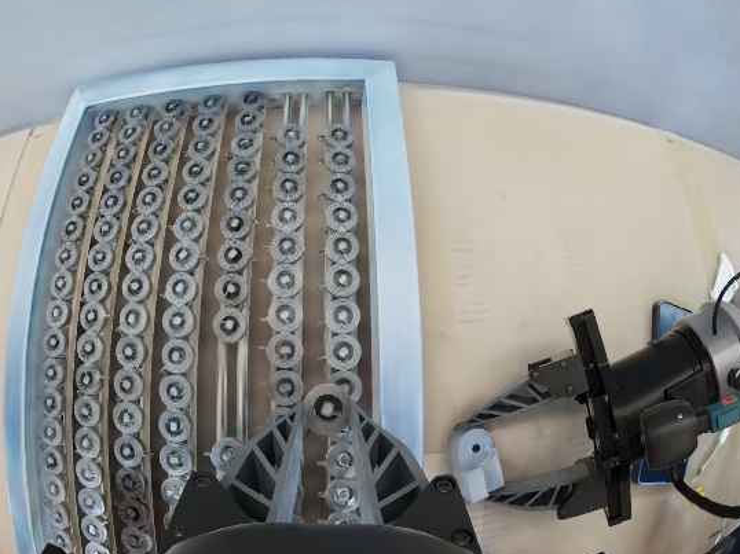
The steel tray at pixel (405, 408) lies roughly 6.4 centimeters from the fingertips.
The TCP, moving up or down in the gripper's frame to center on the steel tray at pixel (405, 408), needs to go 2.7 centimeters down.
